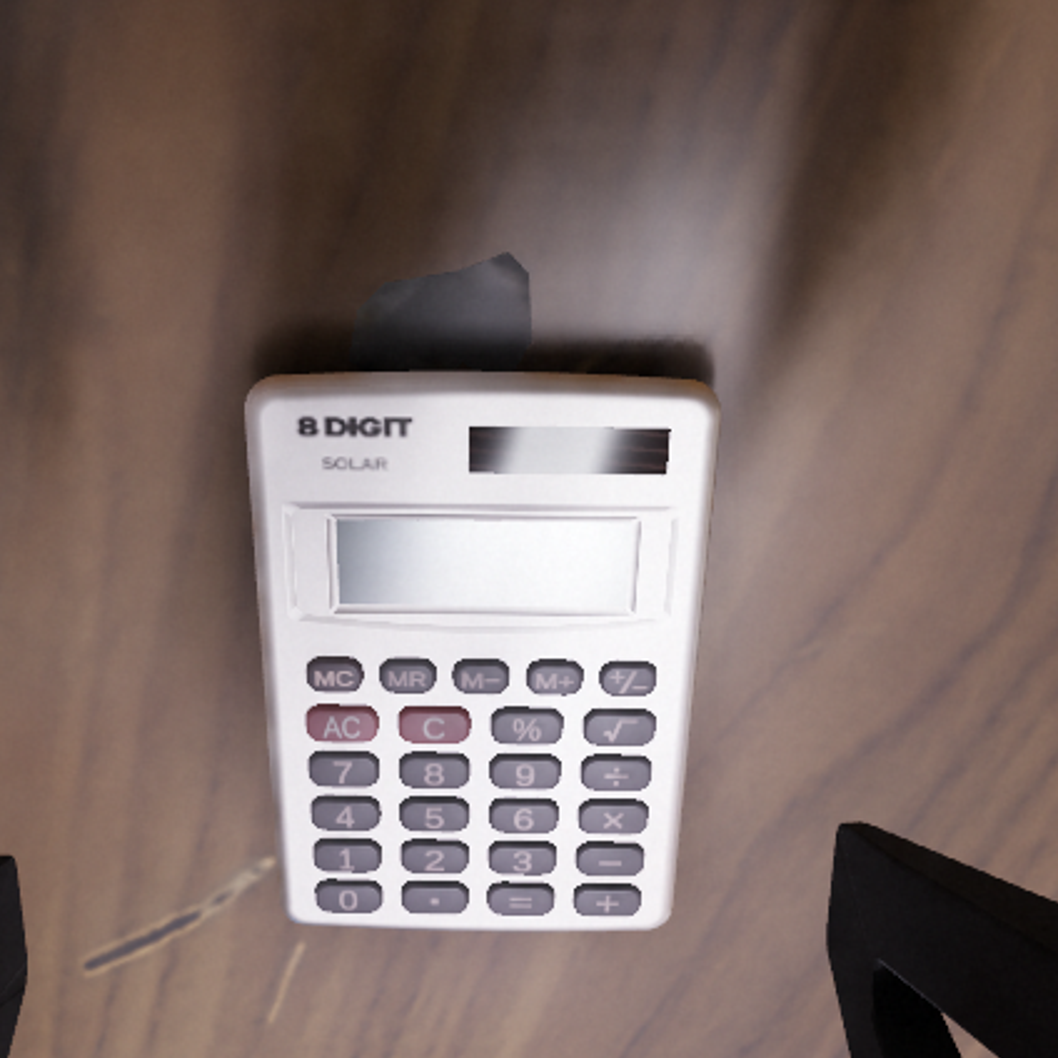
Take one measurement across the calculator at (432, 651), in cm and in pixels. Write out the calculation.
Physical size ~ 5.7 cm
Edges: (262, 651), (698, 651)
Size in pixels = 698 - 262 = 436 px
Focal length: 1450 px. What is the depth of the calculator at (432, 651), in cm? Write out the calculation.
Distance from the camera = focal length * physical size / size in pixels = 1450 * 5.7 / 436 = 19.0 cm
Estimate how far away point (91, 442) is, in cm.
18.3
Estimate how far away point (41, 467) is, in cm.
18.5
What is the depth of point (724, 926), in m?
0.220
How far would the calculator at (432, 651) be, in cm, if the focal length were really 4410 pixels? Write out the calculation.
Distance from the camera = focal length * physical size / size in pixels = 4410 * 5.7 / 436 = 57.7 cm
